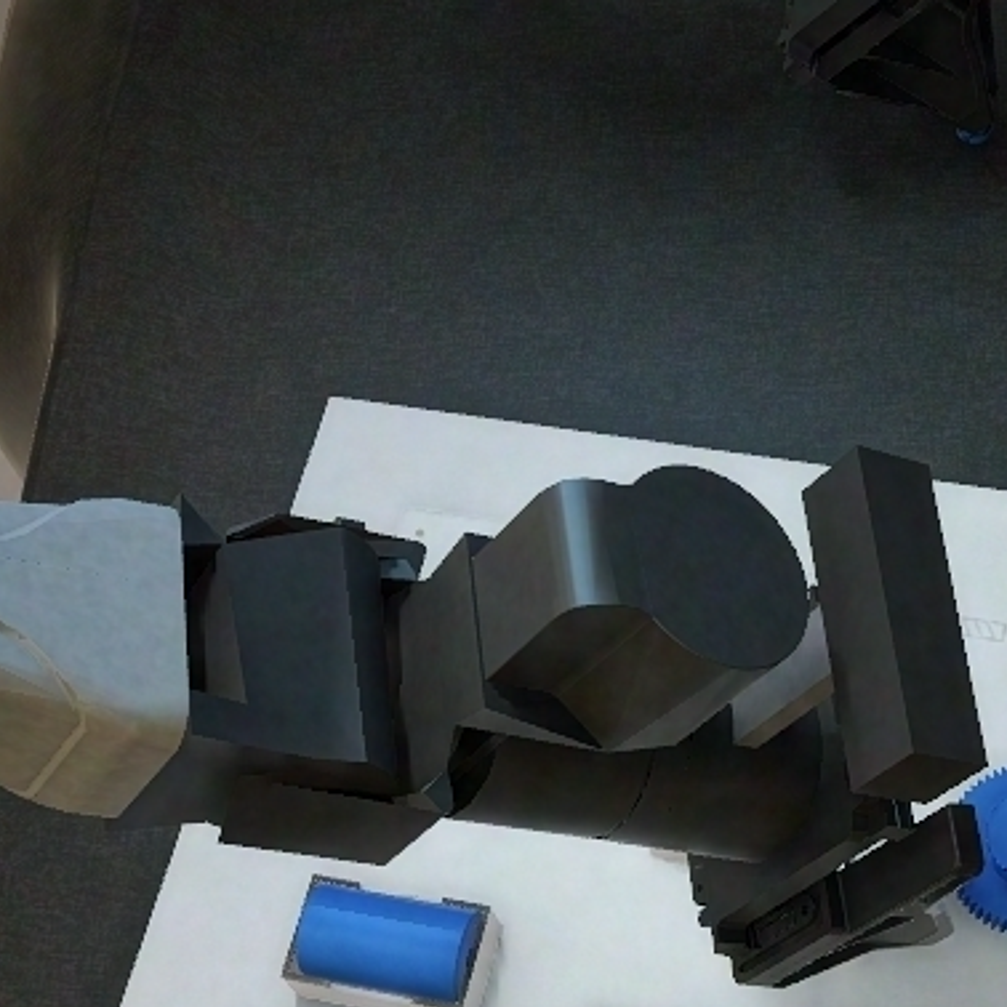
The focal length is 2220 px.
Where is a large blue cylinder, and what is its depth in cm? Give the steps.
Position in the image: (392, 936)
Edge pixels: (299, 926), (468, 957)
Apparent size = √((468 - 299)² + (957 - 926)²) = 172 px
Real size ≈ 5.9 cm
Distance from the camera = focal length · real size / apparent size = 2220 · 5.9 / 172 = 76.2 cm
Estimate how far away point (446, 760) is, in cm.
56.2
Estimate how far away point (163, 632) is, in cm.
52.1
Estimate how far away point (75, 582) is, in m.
0.513
